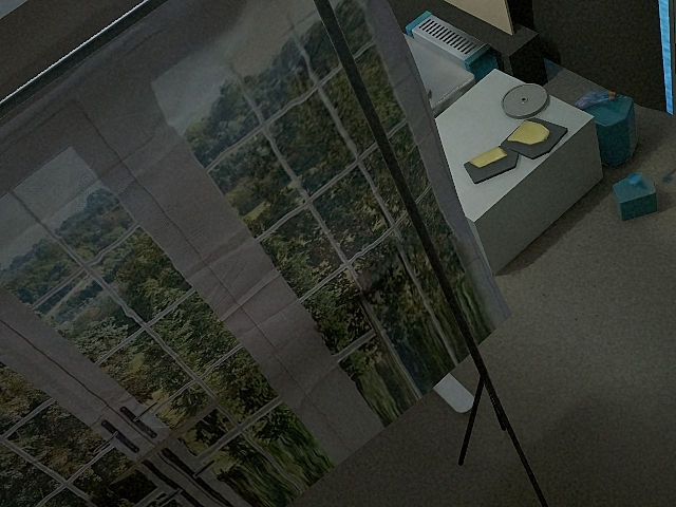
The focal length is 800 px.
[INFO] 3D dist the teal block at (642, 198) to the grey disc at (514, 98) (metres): 0.54
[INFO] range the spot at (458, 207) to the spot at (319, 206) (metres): 0.42
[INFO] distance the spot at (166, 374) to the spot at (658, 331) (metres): 1.53
